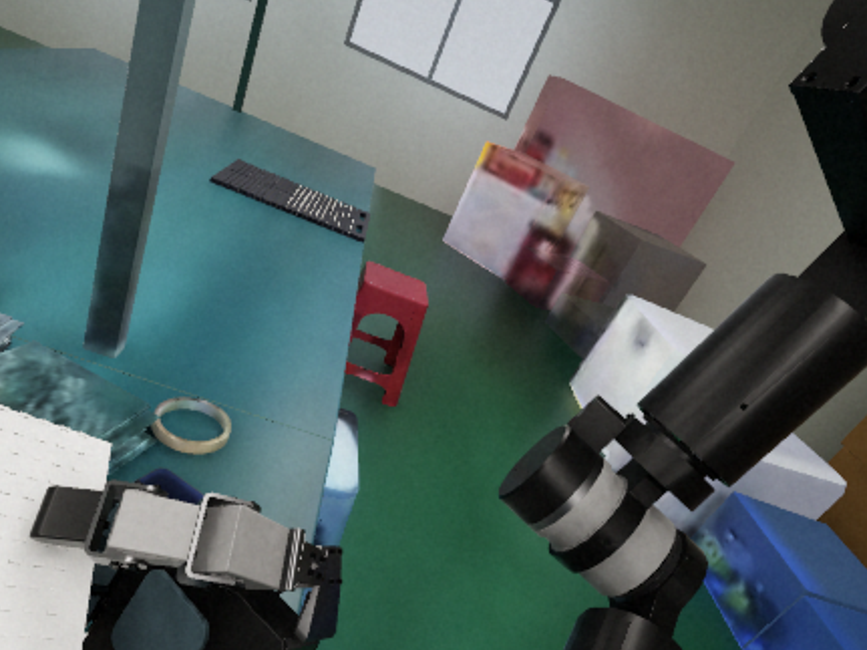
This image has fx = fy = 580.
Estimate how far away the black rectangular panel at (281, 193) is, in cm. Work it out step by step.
True span ≈ 41.7 cm
Opposite edges: (221, 169), (368, 228)
Apparent span = √((368 − 221)² + (228 − 169)²) = 158 px
Depth = focal length × true span / apparent span = 580 × 41.7 / 158 = 153.1 cm
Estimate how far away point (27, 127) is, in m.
1.28
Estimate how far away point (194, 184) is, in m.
1.41
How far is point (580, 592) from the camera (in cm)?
189.2
